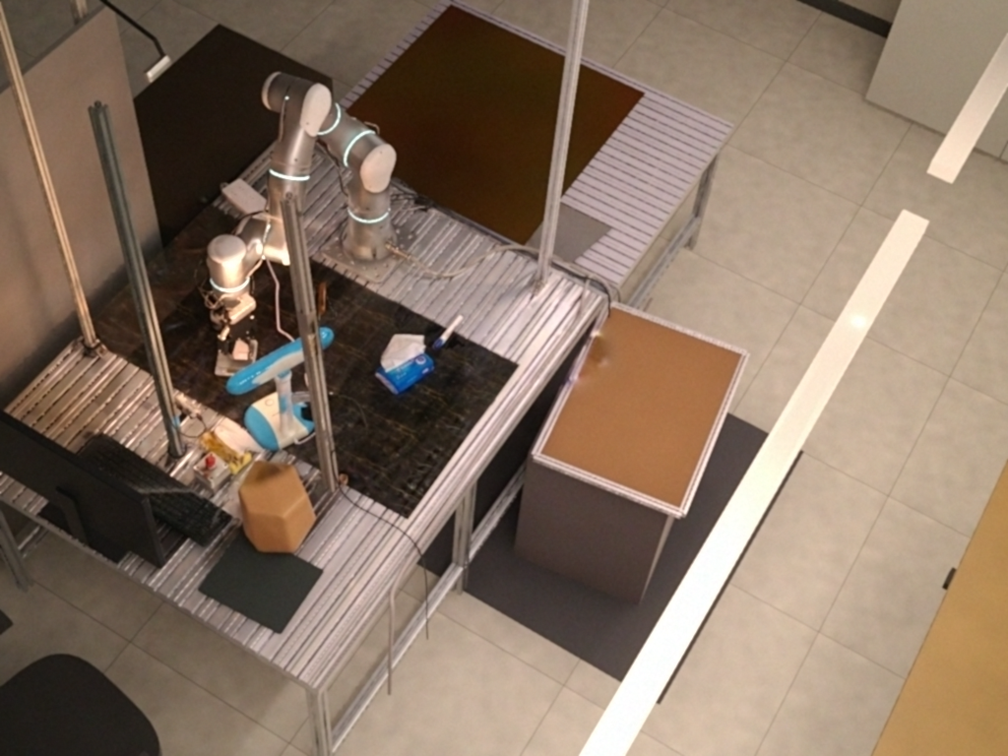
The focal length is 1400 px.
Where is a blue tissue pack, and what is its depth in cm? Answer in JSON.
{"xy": [401, 363], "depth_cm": 399.5}
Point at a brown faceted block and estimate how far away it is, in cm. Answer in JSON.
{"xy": [262, 508], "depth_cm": 356.3}
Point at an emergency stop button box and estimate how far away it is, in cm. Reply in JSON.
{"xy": [216, 474], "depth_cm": 372.0}
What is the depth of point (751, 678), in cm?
437.2
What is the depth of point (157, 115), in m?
4.651
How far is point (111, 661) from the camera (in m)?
4.267
